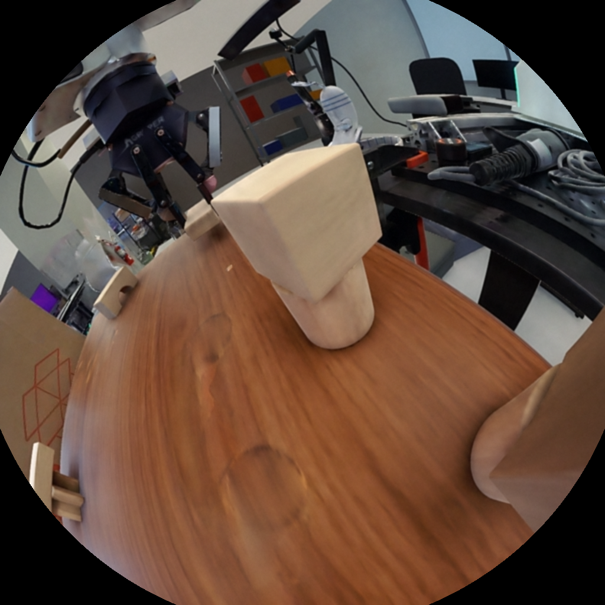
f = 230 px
In this image, the spot at [491, 257] is behind the spot at [357, 285] by roughly 13.4 centimeters.
The spot at [166, 341] is at a depth of 12.5 centimeters.
The vector from the spot at [369, 324] to the spot at [515, 266] has a length of 23.2 centimeters.
From where the picture was taken, the spot at [251, 437] is about 6.8 centimeters away.
The estimated depth of the spot at [369, 324] from the camera is 7.7 centimeters.
The spot at [515, 266] lies at roughly 16.6 centimeters from the camera.
